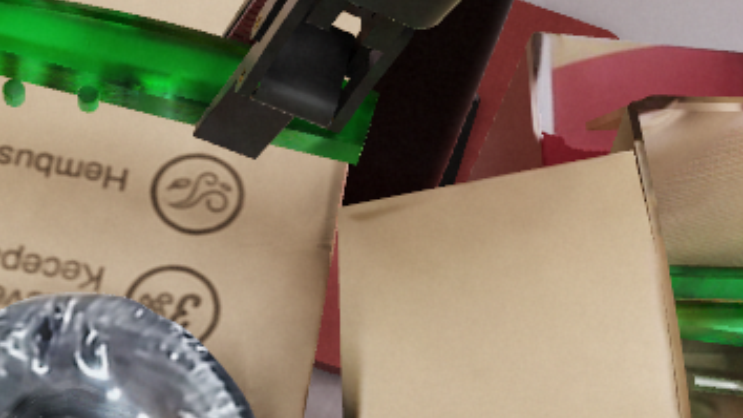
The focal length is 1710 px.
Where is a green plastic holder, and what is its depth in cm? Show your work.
Pixel: (34, 28)
Edge pixels: (62, 92), (77, 2)
Size in pixels = sqrt((77 - 62)**2 + (92 - 2)**2) = 91 px
Physical size ~ 3.1 cm
Distance = focal length * physical size / size in pixels = 1710 * 3.1 / 91 = 58.3 cm
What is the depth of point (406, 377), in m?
0.599
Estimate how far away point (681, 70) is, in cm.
82.3
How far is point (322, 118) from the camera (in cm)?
50.4
